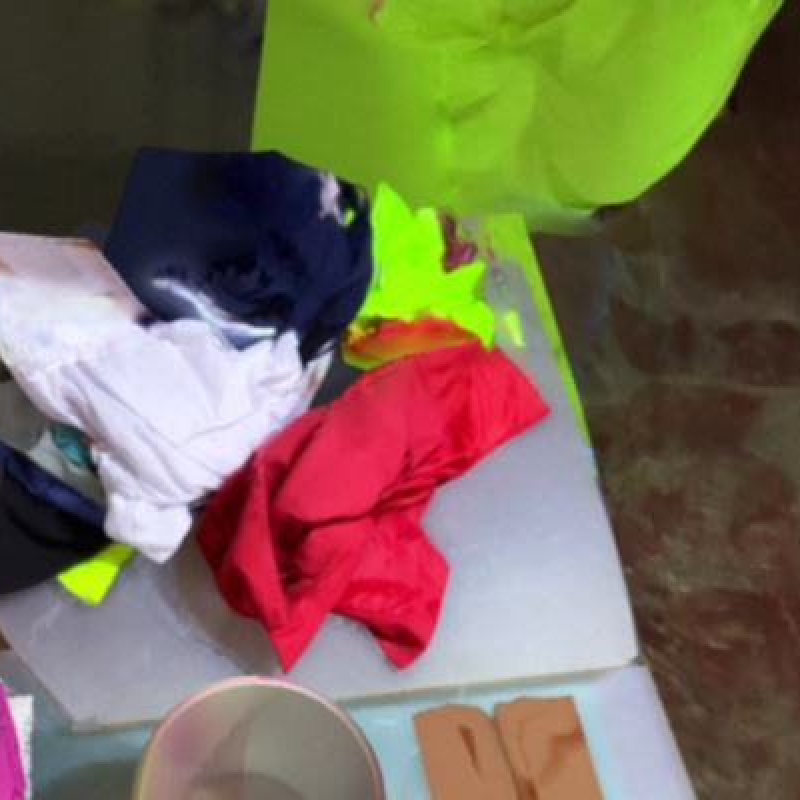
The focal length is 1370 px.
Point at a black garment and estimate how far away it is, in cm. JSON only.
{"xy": [7, 529], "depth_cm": 199.7}
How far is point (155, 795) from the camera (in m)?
1.75
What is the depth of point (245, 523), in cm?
188.1
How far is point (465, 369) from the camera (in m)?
2.13
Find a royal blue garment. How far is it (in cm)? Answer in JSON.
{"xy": [5, 465], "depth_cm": 204.5}
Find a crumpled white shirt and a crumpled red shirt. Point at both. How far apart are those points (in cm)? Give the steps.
Crumpled white shirt: at (109, 351), depth ≈ 189.8 cm
Crumpled red shirt: at (283, 509), depth ≈ 188.9 cm
Offset across the image ≈ 32.5 cm
Depth offset = 189.8 - 188.9 = 0.9 cm
Distance = sqrt(offset across the image^2 + depth offset^2) = sqrt(32.5^2 + 0.9^2) = 32.5 cm
